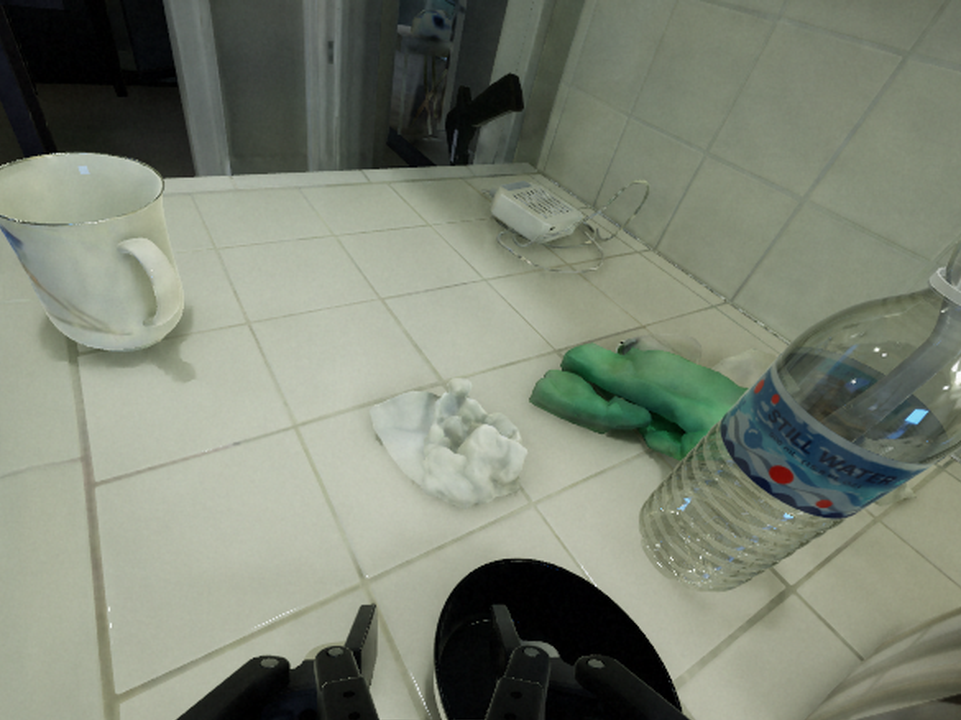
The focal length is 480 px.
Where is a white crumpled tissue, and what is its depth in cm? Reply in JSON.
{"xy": [437, 446], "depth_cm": 29.4}
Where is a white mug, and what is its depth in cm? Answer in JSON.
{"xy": [89, 280], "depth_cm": 26.8}
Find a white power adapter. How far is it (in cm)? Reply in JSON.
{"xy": [529, 219], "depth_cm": 51.0}
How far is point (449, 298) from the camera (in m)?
0.430
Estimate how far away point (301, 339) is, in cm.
36.0
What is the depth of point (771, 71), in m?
0.429
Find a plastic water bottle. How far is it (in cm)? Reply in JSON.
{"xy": [836, 457], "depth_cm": 17.6}
